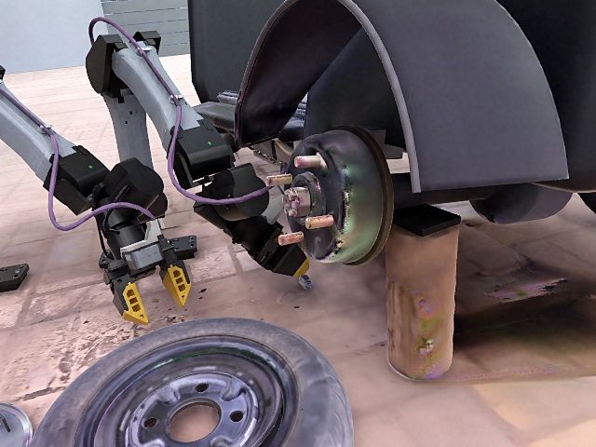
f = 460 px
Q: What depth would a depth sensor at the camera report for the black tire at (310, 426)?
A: 44.5 cm
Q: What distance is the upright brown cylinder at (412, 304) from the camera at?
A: 55.7 cm
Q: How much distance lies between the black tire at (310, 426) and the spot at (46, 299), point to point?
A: 65.5 cm
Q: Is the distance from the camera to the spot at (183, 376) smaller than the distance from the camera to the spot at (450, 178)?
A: no
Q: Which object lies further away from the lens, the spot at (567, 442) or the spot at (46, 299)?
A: the spot at (46, 299)
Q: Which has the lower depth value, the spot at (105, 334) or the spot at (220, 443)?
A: the spot at (220, 443)
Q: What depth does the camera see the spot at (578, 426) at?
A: 51.8 cm
